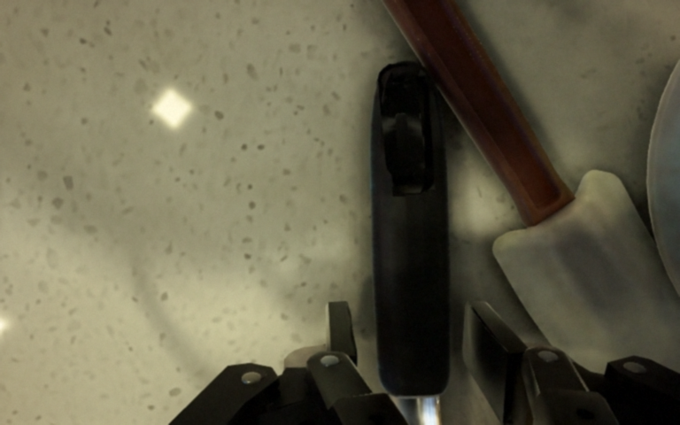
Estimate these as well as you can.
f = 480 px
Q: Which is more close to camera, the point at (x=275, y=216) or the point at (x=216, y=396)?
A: point at (x=216, y=396)
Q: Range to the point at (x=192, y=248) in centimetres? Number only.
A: 17.5
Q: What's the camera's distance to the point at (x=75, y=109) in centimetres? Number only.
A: 17.1
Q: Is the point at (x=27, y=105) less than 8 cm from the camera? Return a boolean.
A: false
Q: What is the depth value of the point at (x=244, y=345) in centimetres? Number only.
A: 17.7
